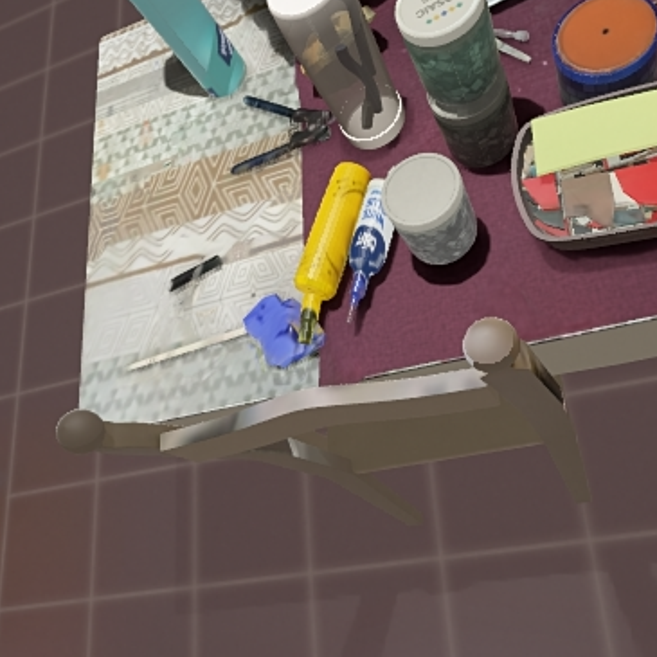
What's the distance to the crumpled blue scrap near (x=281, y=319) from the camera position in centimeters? 98.1 cm.
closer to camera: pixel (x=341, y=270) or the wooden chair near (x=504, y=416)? Pixel (x=341, y=270).
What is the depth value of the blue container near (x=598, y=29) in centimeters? 85.4 cm.
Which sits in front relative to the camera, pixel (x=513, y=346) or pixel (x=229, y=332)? Pixel (x=513, y=346).
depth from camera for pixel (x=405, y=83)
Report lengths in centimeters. 106.9 cm.
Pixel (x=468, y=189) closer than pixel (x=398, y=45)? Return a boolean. True
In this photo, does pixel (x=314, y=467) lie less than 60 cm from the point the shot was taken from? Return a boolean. False
